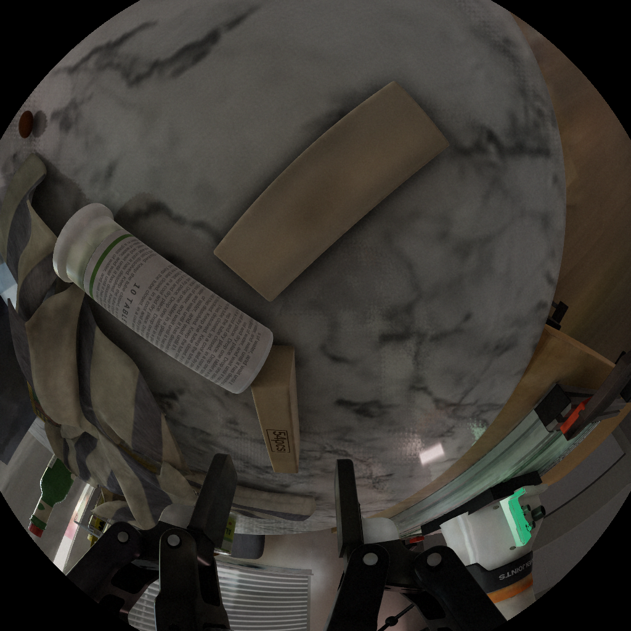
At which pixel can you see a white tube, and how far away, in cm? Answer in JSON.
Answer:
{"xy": [204, 328], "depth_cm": 7.2}

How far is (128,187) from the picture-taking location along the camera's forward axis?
70mm

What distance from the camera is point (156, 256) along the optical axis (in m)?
0.07

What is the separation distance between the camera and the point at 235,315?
0.08 m

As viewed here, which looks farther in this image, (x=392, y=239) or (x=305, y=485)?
(x=305, y=485)

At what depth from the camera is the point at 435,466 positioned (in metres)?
0.17

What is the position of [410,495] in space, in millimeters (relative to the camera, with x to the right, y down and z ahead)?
(105, 199, 212)

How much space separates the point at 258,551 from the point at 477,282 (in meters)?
0.89

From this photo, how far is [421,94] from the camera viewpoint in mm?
55

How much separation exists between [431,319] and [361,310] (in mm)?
32

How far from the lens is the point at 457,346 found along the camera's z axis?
106 millimetres

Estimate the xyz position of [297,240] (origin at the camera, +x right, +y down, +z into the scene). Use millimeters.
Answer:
(-5, -21, 68)

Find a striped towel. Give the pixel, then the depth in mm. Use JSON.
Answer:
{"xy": [51, 360], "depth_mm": 70}

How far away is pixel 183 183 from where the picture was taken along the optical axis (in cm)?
7.1

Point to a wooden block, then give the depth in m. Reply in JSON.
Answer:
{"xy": [264, 387], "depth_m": 0.084}

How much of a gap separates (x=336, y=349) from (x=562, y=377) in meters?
0.26

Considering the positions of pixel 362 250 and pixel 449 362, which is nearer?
pixel 362 250

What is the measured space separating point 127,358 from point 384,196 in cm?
13.5

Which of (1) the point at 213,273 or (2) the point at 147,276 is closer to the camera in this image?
(2) the point at 147,276

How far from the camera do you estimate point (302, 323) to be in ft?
0.33
